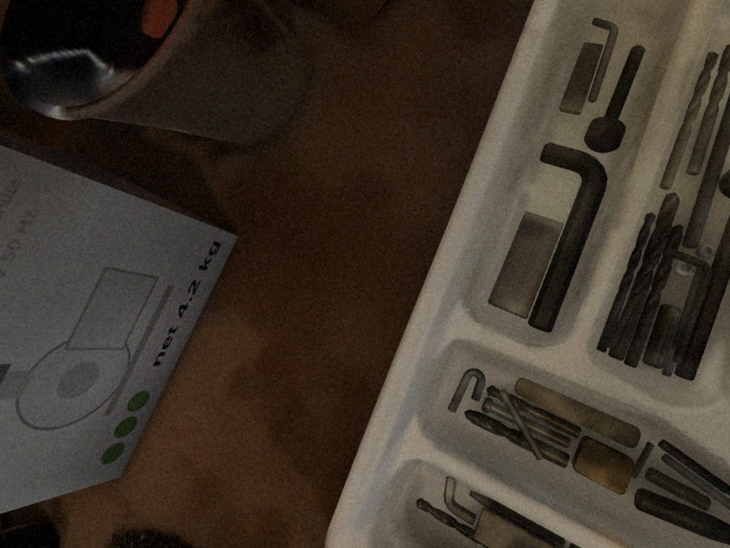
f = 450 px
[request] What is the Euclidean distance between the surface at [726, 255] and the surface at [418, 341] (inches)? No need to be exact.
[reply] The real-world distance between the surface at [726, 255] and the surface at [418, 341] is approximately 7 inches.
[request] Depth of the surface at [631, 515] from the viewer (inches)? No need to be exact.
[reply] The picture puts the surface at [631, 515] at a depth of 9 inches.
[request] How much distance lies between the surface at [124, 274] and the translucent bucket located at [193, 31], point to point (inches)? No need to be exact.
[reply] Straight-line distance, the surface at [124, 274] to the translucent bucket located at [193, 31]: 6 inches.
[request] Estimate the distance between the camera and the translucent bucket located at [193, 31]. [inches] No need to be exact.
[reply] Seen from the camera, the translucent bucket located at [193, 31] lies at a depth of 9 inches.
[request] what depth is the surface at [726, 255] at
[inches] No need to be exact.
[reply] The surface at [726, 255] sits 9 inches from the camera.
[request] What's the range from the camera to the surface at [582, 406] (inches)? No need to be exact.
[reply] The distance between the lens and the surface at [582, 406] is 10 inches.
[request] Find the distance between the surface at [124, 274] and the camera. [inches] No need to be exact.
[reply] In camera coordinates, the surface at [124, 274] has a depth of 11 inches.
